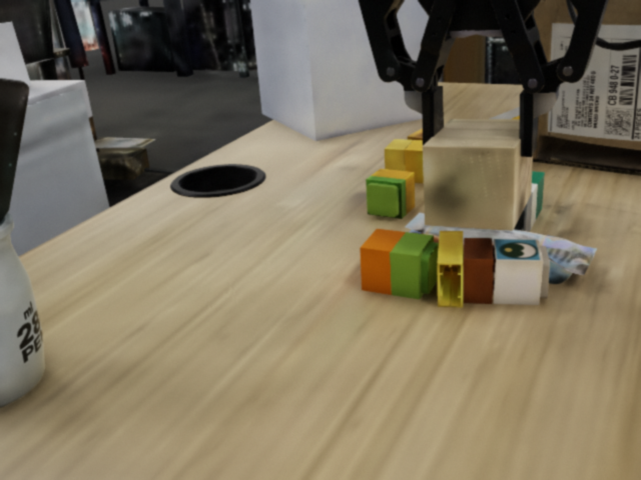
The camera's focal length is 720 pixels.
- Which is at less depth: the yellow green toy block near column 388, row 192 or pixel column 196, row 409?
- Pixel column 196, row 409
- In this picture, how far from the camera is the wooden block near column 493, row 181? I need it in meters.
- 0.418 metres
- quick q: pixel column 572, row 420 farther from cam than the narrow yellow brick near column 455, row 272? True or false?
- False
